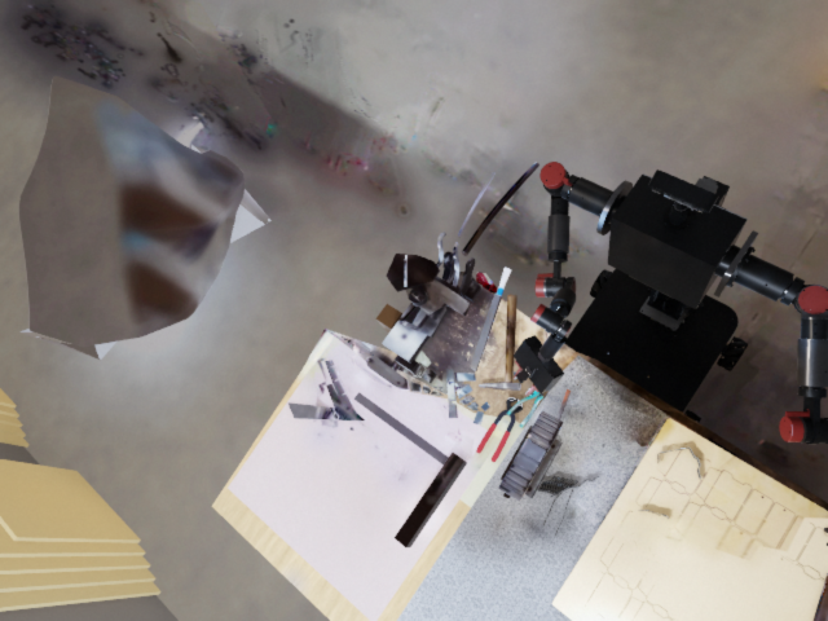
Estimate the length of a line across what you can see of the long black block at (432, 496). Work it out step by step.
Physical size ~ 30.6 cm
Edges: (401, 544), (459, 456)
Apparent size = sqrt((459 - 401)**2 + (544 - 456)**2) = 105 px
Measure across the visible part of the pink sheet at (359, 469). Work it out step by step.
Physical size ~ 62.8 cm
Edges: (300, 556), (412, 392)
Apparent size = sqrt((412 - 300)**2 + (556 - 392)**2) = 199 px
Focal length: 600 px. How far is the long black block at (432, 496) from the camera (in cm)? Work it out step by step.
Depth = focal length * physical size / apparent size = 600 * 30.6 / 105 = 174.9 cm
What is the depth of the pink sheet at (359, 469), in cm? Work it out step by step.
Depth = focal length * physical size / apparent size = 600 * 62.8 / 199 = 189.3 cm
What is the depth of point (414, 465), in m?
1.92
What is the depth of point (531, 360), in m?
1.71
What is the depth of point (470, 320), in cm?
204.6
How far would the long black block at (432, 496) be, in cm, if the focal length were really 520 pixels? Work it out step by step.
Depth = focal length * physical size / apparent size = 520 * 30.6 / 105 = 151.5 cm
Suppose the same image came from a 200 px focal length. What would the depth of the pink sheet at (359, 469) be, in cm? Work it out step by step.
Depth = focal length * physical size / apparent size = 200 * 62.8 / 199 = 63.1 cm
